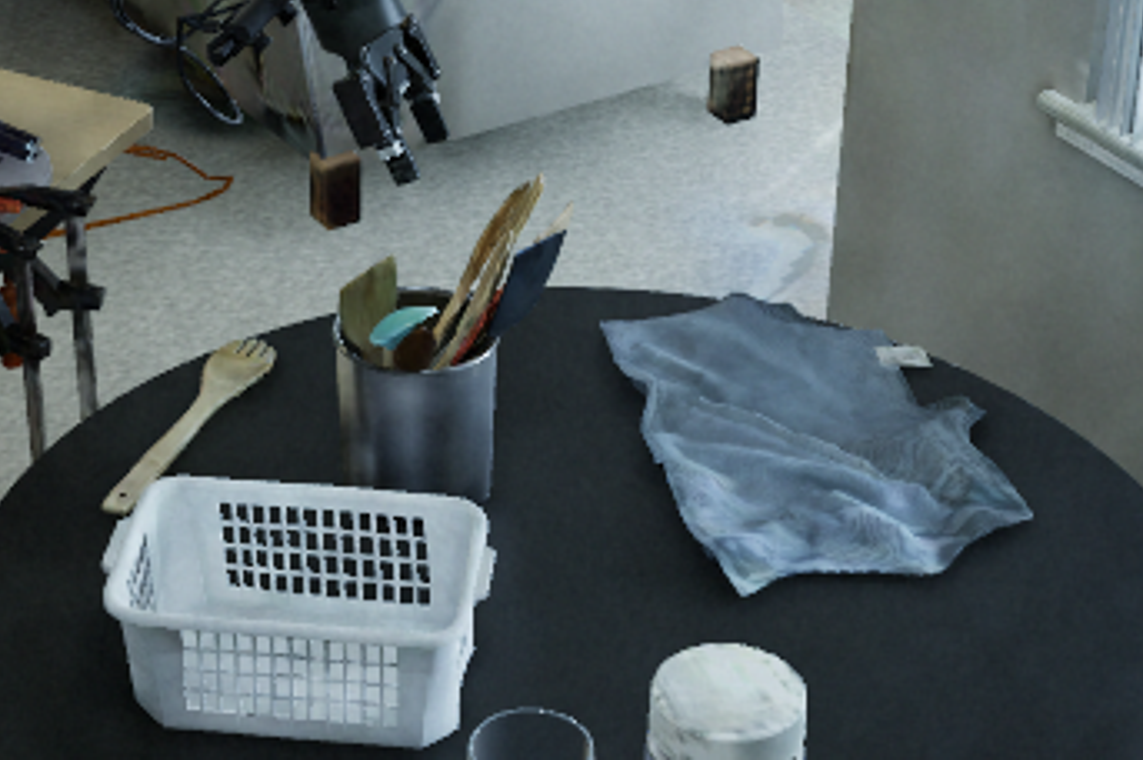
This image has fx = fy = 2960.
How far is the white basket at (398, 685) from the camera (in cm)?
226.4
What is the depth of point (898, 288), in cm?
337.3
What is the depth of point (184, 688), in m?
2.278
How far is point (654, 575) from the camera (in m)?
2.498
